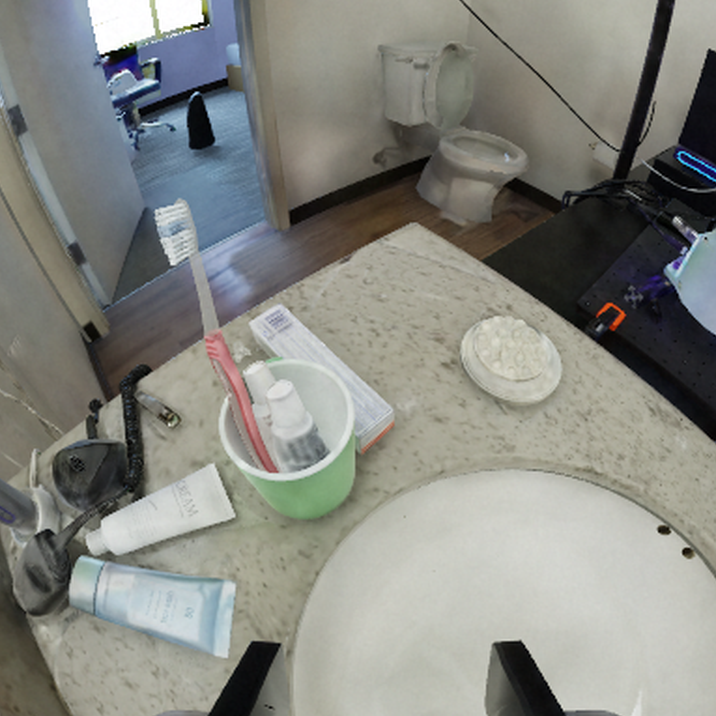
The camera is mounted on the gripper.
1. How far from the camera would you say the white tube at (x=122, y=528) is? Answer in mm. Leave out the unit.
237
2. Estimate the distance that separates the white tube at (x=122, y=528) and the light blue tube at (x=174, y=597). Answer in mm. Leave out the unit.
59
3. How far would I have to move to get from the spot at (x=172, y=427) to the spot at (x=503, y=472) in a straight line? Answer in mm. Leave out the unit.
273
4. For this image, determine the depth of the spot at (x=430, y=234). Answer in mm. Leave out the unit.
468
